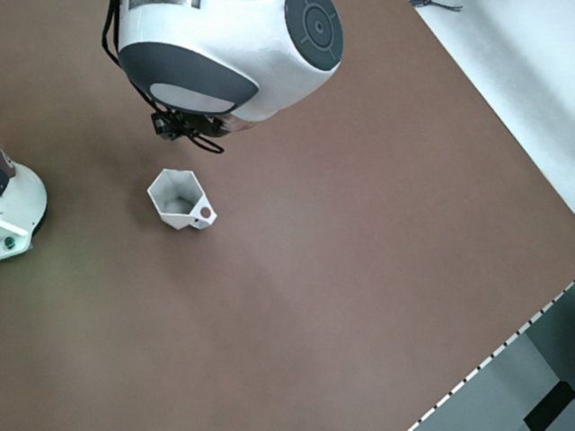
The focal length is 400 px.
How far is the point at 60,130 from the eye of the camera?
2.380 ft

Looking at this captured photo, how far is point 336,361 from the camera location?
2.326 feet

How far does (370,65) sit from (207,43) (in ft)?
2.338

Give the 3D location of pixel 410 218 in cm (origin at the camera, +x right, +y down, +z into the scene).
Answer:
(25.3, 0.7, 82.8)

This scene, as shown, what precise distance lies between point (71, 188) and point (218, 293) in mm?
316

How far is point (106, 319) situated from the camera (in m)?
0.650

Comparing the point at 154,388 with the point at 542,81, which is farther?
the point at 542,81

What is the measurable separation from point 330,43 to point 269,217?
0.462 m

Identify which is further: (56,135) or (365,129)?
(365,129)

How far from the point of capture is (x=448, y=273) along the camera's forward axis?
80.9 centimetres

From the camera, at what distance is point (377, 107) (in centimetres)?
89.5

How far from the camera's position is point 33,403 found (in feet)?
1.953

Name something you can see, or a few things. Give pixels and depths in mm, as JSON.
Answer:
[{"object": "white cup", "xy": [181, 201], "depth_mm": 731}]

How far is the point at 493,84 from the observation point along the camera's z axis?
3.308 ft

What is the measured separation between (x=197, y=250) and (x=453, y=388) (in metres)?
0.534

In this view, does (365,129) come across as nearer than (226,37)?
No

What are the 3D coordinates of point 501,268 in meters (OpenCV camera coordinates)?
(0.449, 0.112, 0.839)

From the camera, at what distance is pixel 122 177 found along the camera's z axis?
724 millimetres
